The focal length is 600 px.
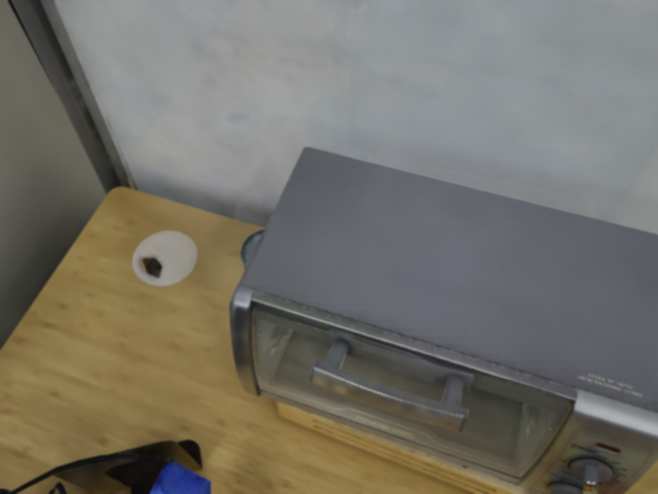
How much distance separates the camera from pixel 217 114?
77.8cm

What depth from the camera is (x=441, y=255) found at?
0.56 meters

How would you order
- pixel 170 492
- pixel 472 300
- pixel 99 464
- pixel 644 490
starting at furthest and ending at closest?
pixel 644 490 → pixel 99 464 → pixel 472 300 → pixel 170 492

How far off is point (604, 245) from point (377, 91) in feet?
0.94

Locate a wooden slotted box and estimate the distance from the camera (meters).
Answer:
(475, 484), 0.647 meters

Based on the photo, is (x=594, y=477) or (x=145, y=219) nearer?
(x=594, y=477)

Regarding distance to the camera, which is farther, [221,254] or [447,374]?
[221,254]

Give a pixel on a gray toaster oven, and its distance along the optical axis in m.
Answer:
(325, 319), 0.531 m

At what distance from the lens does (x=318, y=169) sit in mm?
619

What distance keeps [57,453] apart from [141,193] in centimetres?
38.5

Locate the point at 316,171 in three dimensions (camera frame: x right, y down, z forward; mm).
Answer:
(-13, -78, 618)

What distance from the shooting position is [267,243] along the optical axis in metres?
0.57

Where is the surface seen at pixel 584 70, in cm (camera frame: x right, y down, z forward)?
(24.2, -16.7, 56.4)

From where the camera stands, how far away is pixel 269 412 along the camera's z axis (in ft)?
2.41

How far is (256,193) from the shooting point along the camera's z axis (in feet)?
2.94

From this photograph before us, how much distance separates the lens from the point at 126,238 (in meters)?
0.87

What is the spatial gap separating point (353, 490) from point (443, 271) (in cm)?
29.9

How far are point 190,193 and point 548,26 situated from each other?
59.9 cm

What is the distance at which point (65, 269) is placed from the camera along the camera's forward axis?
0.84 m
